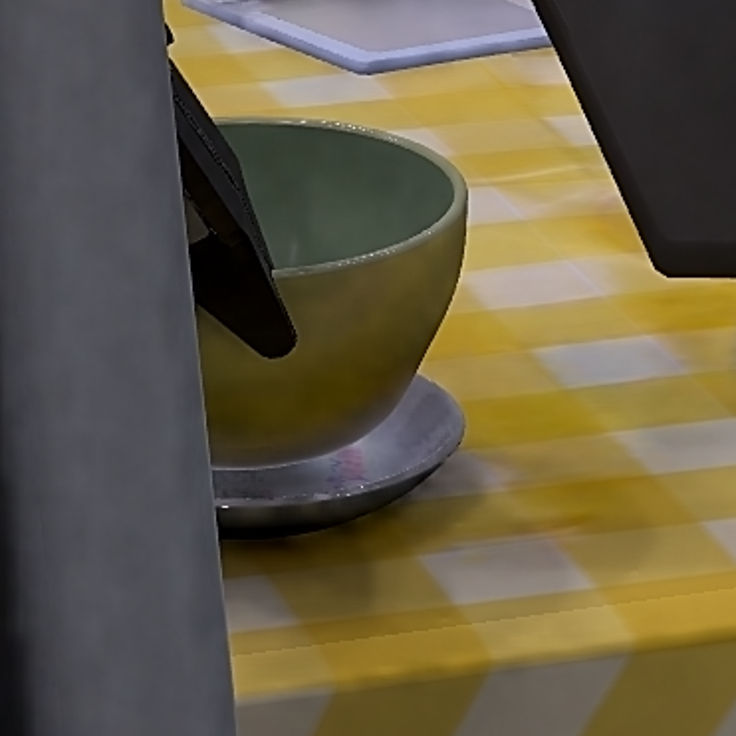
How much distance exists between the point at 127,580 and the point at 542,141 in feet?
2.412

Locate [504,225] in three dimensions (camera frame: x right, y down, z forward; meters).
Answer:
(0.033, -0.034, 1.194)

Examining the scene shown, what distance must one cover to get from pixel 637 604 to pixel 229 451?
0.287 ft

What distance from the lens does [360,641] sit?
0.962 metres

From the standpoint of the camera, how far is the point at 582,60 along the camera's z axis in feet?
3.413

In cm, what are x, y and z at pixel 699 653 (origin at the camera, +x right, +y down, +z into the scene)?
(6.5, 5.6, 96.8)

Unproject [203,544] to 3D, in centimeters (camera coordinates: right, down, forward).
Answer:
(-1.8, 1.9, 53.6)

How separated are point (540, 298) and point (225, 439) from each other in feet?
0.576

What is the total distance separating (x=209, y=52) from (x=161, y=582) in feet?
2.662

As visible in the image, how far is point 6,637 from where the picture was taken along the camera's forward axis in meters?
0.539

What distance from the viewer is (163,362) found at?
53.3 cm

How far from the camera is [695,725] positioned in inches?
38.29

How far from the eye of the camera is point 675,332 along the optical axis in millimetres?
1126

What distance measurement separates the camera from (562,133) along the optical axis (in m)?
1.265

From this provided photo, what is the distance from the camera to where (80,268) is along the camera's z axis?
530 millimetres

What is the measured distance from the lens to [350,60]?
1317 millimetres

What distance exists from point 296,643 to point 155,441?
17.00 inches
